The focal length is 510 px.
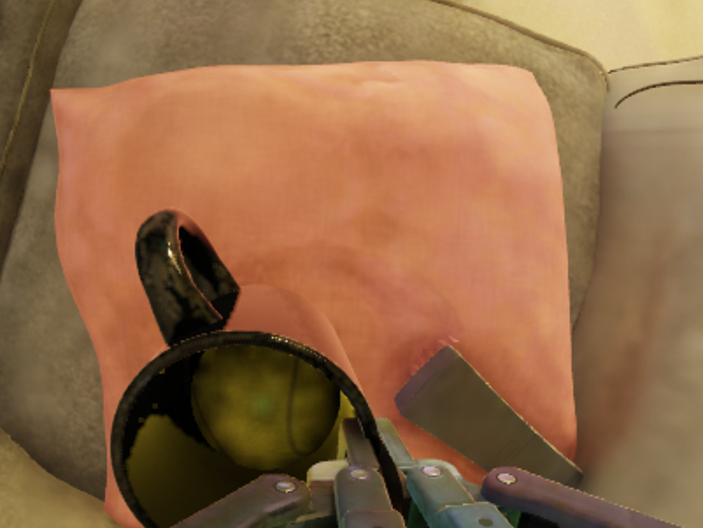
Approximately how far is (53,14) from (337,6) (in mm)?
283

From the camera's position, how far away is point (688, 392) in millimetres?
307

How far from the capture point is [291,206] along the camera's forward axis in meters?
0.33

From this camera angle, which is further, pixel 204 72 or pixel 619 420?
pixel 619 420

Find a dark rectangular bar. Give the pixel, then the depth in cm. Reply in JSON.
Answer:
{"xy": [460, 406], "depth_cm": 31.6}

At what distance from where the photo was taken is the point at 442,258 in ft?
1.08

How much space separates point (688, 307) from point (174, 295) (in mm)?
354

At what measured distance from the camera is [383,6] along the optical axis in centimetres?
45.7

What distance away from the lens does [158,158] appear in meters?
0.32

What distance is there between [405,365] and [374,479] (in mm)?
240

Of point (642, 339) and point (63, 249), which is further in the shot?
point (642, 339)

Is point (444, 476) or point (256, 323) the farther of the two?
point (256, 323)

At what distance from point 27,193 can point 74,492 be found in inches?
11.94

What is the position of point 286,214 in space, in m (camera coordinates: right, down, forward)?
(-0.042, -0.032, 0.327)

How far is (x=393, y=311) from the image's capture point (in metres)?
0.35

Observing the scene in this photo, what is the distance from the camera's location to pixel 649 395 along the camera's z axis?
0.34 m

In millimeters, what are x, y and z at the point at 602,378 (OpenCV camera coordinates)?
(229, 97, 416)

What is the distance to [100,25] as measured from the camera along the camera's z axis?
44.4 centimetres
